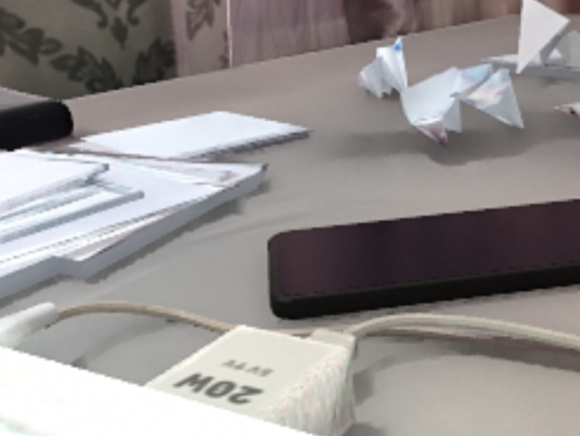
Question: Can you tell how far the black phone near (564, 259) is from the camera, in millimetres?
Answer: 252 mm.

Question: Could you estimate how far the point at (358, 268) is from the camera, in millimetres?
Answer: 265 mm.

Question: Depth check: is the point at (271, 361) in front of the point at (138, 214) from the camera's point of view? (yes/no)
Answer: Yes.

Question: Say the depth of the point at (249, 183). (Unit: millimetres)
Answer: 402 mm.

Question: distance camera the point at (462, 17)
(Unit: millimetres)
Answer: 1289 mm.

Question: What's the camera's distance to the point at (200, 145), in millimetres?
Answer: 485 mm.

Question: Is the point at (311, 306) nearer than 500 mm to the camera or not? (yes/no)
Answer: Yes.

